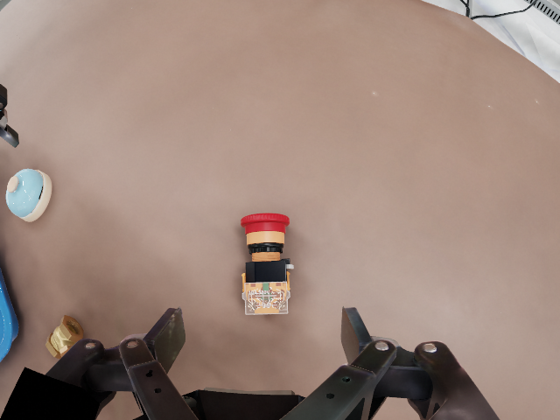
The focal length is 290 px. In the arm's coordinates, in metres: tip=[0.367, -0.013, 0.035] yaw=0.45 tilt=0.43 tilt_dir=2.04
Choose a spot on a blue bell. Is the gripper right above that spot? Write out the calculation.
Blue bell: at (20, 191)
Spot straight below the gripper: (272, 315)
Error right in the picture: about -0.283 m
Error up in the picture: about 0.111 m
Picture right, in the arm's axes = (cos(yaw), sin(yaw)) = (cos(0.45), sin(0.45)) = (0.900, 0.435)
Picture up, in the arm's axes = (-sin(yaw), cos(yaw)) = (-0.435, 0.900)
Move = error right * picture right + error up * picture up = -0.283 * (0.900, 0.435) + 0.111 * (-0.435, 0.900) = (-0.303, -0.023) m
Goal = tip + move = (0.367, -0.013) + (-0.303, -0.023) = (0.064, -0.036) m
Distance to move = sqrt((-0.303)^2 + (-0.023)^2) = 0.304 m
Lined up (within 0.02 m)? 0.304 >= 0.02, so no
